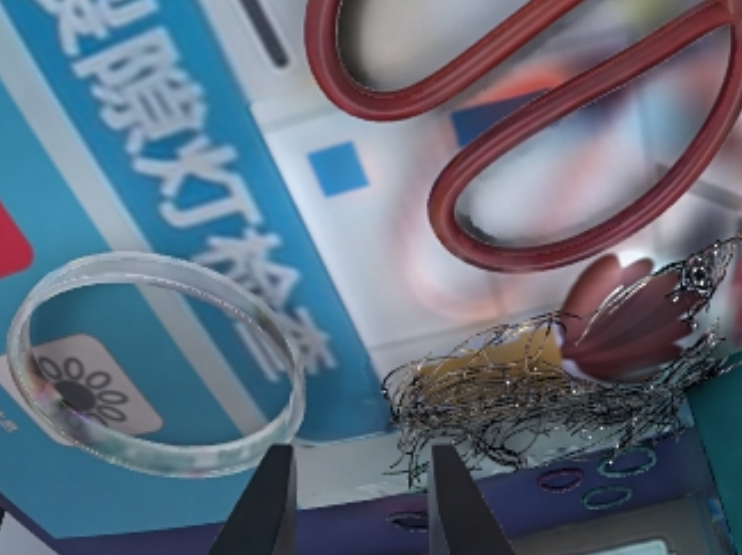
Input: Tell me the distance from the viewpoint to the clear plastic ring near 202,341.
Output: The clear plastic ring near 202,341 sits about 7.7 inches away.
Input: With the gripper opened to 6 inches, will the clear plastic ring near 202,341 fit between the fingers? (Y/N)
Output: Y
